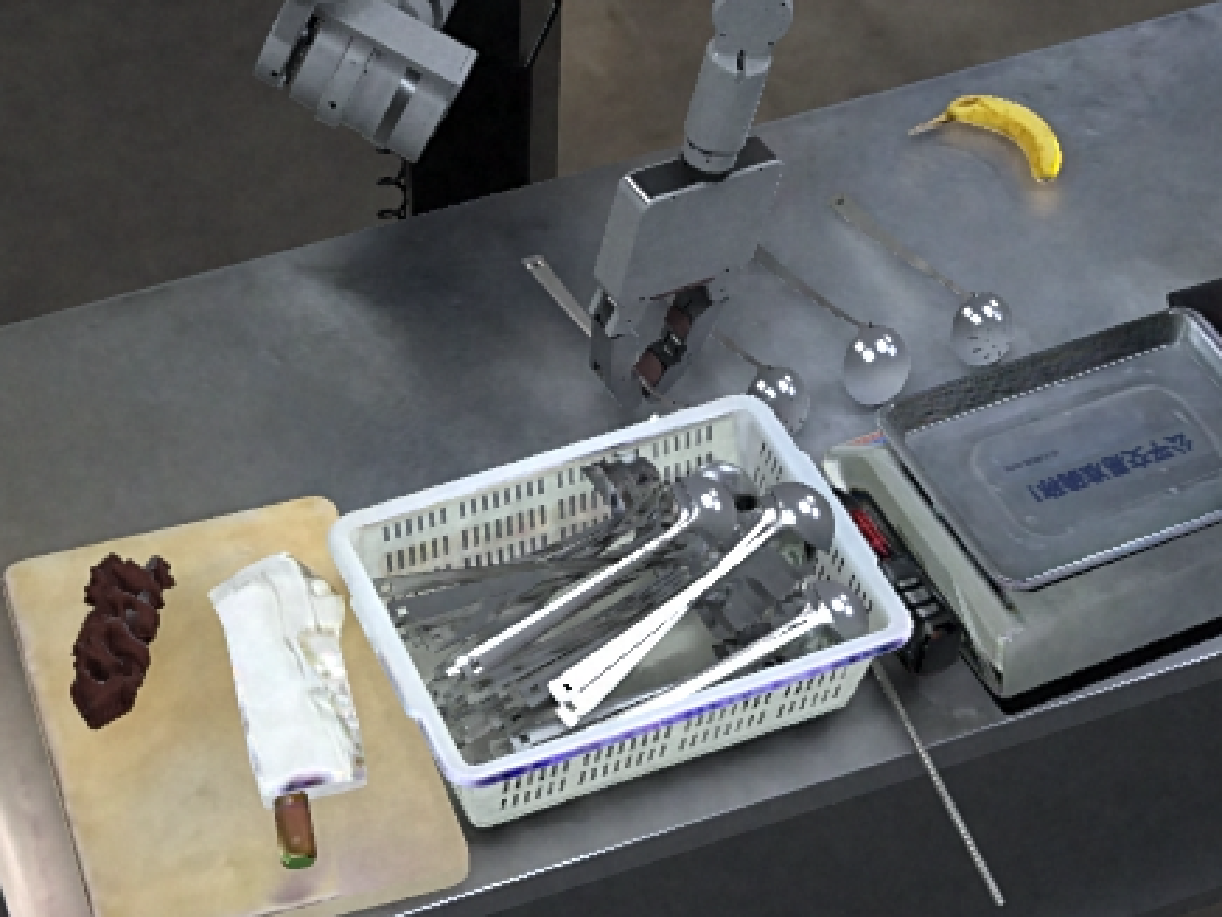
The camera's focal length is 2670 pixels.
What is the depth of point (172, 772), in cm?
227.3
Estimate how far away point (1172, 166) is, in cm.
277.9
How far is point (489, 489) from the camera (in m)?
2.353
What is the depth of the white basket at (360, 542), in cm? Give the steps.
True size ≈ 43.4 cm
Opposite edges: (389, 679), (854, 522)
Size in the image = √((854 − 389)² + (679 − 522)²) = 491 px
Distance = focal length × true size / size in the image = 2670 × 43.4 / 491 = 236.0 cm
